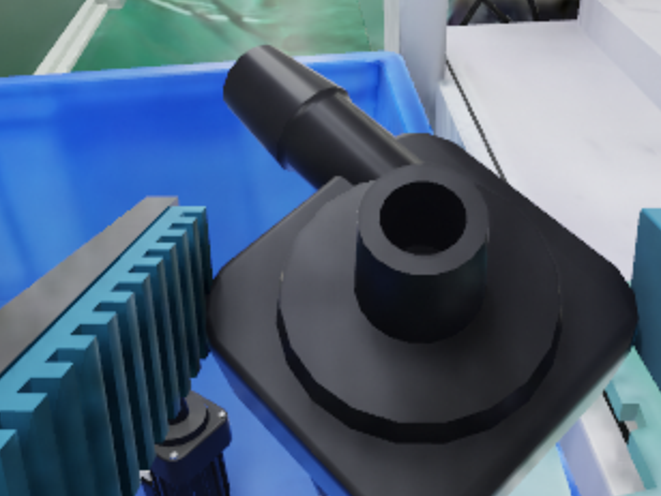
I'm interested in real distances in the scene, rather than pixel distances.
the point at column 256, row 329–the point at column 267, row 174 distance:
47.0 centimeters.
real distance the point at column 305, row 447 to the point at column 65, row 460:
3.1 centimeters.
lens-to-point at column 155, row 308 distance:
7.1 centimeters.
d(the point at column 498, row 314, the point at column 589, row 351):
1.1 centimeters.
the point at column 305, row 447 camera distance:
7.8 centimeters.
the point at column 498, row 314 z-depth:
7.8 centimeters.
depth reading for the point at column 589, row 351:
8.0 centimeters.
